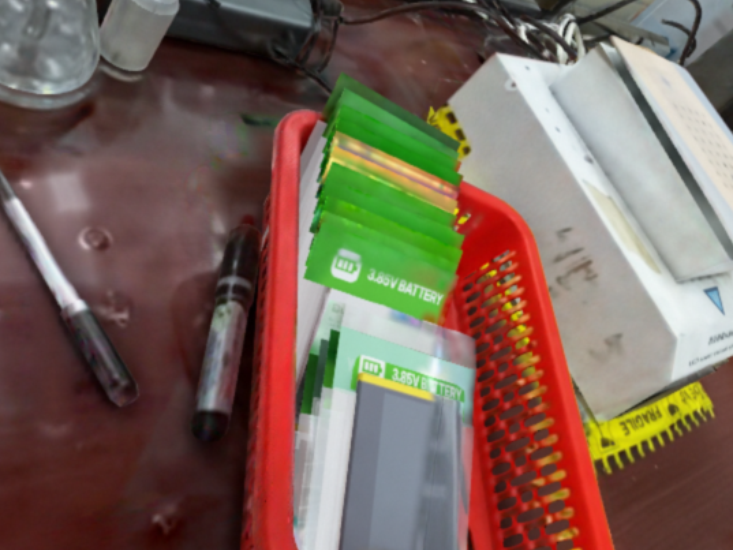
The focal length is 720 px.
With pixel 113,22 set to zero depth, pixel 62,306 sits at -0.08 m.
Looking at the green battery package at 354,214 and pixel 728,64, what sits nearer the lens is the green battery package at 354,214.
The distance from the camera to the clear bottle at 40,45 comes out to 0.37 m.
